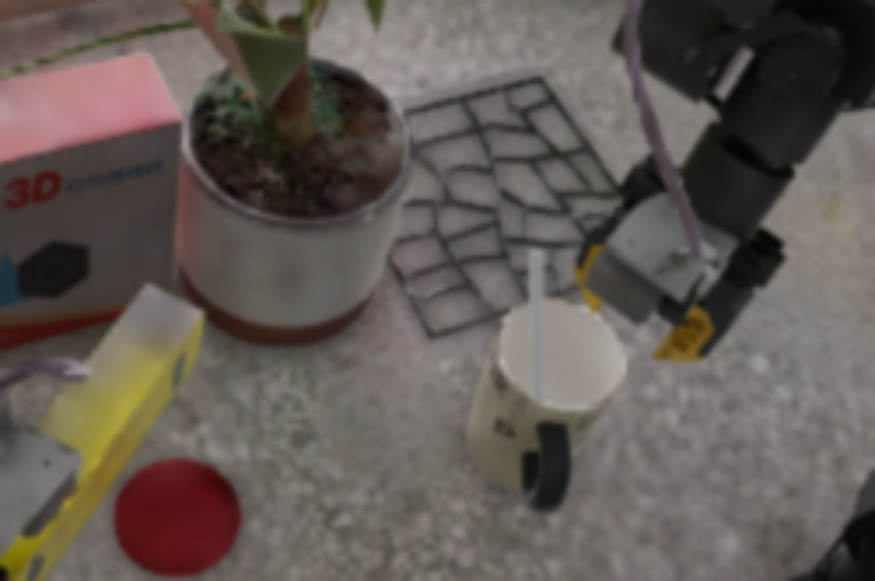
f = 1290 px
Q1. For the red round coaster, is its width over 200 millimetres?
a: Yes
b: No
A1. b: No

Q2. How far is it from the red round coaster seen at column 187, row 540 over to the cream mug seen at column 579, row 372?
a: 72 millimetres
b: 301 millimetres
c: 35 millimetres
d: 147 millimetres
A2. b: 301 millimetres

